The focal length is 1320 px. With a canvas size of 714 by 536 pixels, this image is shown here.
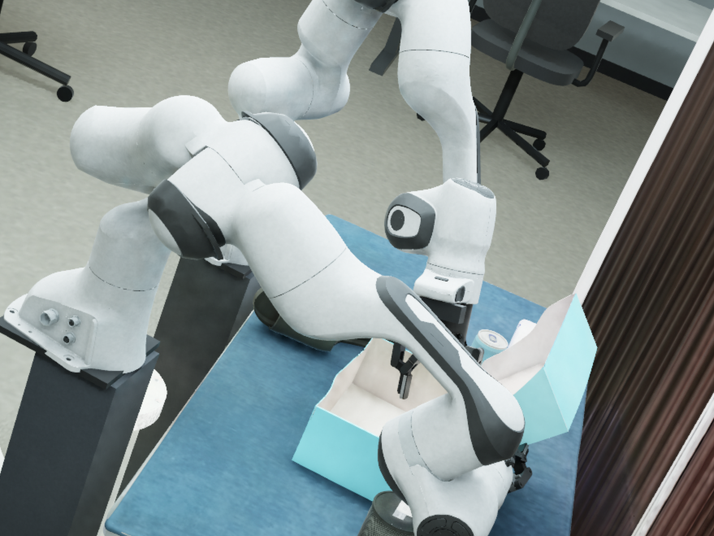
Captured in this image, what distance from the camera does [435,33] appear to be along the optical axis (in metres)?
2.005

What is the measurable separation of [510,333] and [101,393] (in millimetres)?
921

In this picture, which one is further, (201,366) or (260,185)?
(201,366)

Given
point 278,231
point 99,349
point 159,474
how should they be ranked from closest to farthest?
point 278,231 → point 159,474 → point 99,349

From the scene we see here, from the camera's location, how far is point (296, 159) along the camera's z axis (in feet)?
5.187

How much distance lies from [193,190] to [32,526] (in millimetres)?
825

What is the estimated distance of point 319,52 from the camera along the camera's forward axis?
2233 mm

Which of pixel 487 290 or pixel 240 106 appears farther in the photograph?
pixel 487 290

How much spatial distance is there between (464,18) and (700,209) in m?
0.995

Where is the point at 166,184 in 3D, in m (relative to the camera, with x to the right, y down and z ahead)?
(-0.226, -0.099, 1.564)

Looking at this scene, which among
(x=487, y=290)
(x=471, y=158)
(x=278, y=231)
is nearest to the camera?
(x=278, y=231)

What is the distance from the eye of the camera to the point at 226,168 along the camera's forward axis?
1.556 metres

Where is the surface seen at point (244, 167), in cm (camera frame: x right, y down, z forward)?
(-13.2, -11.9, 155.9)

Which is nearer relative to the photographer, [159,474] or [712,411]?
[159,474]

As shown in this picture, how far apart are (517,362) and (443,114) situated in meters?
0.415

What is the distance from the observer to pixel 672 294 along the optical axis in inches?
112.02

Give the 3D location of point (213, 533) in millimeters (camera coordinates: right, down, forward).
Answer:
(-191, 354, 1758)

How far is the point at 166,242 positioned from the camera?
1.570m

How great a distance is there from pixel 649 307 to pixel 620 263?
0.164m

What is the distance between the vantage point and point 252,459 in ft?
6.347

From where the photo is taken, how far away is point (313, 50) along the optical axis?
88.08 inches

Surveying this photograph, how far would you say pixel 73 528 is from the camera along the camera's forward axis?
6.906 feet

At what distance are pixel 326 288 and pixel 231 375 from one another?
647 millimetres
